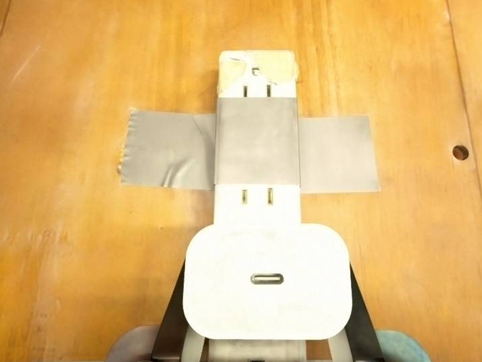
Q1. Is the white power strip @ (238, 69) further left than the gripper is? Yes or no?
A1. Yes

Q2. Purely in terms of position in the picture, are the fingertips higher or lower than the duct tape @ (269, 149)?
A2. Lower

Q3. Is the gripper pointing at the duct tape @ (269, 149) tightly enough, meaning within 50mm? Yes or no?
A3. Yes

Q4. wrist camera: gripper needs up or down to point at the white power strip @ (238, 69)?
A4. up

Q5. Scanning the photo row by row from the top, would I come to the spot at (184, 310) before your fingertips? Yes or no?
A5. No

